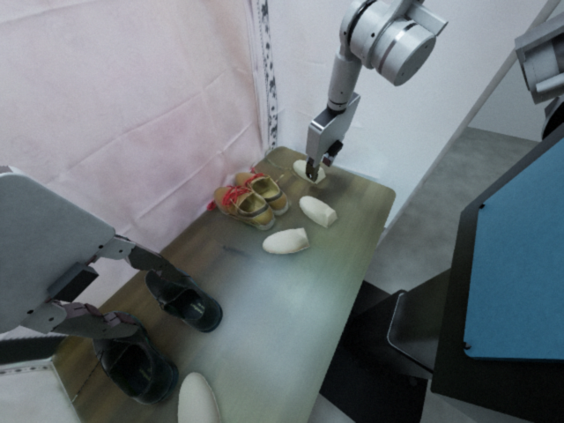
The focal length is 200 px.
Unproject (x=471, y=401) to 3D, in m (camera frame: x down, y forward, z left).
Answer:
(0.161, 0.168, -0.160)

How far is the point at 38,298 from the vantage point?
242mm

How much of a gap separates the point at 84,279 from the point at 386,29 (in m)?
0.524

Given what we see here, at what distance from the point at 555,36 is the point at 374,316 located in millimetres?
688

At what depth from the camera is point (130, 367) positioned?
1.538 ft

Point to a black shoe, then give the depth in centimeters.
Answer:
(183, 307), 54.6 centimeters

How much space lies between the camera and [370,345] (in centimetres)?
54.6

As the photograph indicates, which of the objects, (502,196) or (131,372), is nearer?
(502,196)

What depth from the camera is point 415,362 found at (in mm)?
424

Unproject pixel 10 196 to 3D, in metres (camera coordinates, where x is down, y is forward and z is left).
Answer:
(-0.016, 0.201, 0.276)

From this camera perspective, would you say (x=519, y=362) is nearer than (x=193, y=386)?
Yes

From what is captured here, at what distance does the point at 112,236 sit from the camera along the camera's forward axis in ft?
0.944

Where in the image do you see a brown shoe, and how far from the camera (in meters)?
[247, 210], 0.710 meters

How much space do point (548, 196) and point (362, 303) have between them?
923 millimetres

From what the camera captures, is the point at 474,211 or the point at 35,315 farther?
the point at 474,211

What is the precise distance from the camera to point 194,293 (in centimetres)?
57.2

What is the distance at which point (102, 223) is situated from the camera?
27.3 cm

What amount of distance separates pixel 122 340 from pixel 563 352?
0.649m

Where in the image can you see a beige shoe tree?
[270, 244]

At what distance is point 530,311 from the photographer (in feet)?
0.495
